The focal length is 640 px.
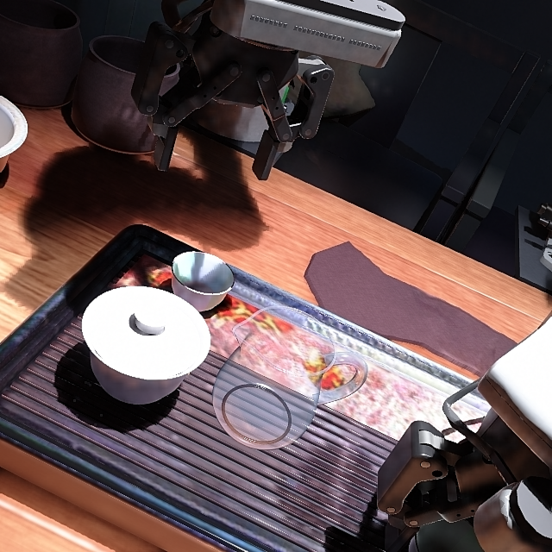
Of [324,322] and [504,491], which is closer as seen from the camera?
[504,491]

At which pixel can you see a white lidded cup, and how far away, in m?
(127, 389), 0.427 m

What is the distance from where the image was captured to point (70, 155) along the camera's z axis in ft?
2.512

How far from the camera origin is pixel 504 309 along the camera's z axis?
2.685 feet

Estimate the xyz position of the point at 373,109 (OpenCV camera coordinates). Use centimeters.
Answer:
(25.6, -43.4, 166.4)

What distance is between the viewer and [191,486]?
1.403 ft

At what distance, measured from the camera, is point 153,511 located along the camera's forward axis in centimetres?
39.7

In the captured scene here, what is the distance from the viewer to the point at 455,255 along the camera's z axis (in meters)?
0.885

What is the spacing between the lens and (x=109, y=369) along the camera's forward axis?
41.6 cm

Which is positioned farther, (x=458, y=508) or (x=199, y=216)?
(x=199, y=216)

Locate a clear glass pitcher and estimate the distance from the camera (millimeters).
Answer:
(279,389), 429 millimeters

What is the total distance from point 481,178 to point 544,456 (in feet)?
3.455

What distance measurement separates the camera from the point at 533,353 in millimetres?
277

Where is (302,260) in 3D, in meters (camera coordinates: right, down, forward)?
(0.031, -0.018, 0.755)

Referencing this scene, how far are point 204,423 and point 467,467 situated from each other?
7.83 inches

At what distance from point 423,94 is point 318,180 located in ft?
2.719

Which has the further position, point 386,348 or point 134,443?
point 386,348

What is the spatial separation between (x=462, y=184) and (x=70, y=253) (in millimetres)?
794

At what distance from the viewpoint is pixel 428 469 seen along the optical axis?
35.6 cm
